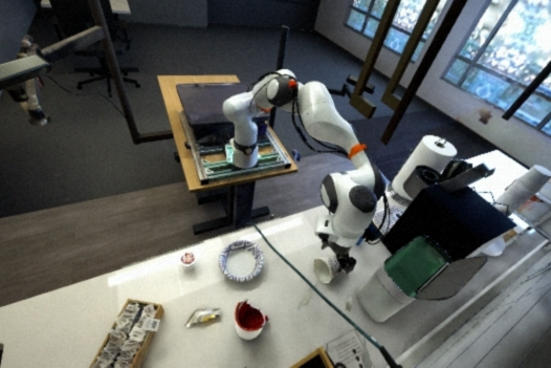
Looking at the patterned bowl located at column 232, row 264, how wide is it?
It measures about 14.8 cm.
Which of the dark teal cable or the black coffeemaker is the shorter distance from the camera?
The dark teal cable sits closer.
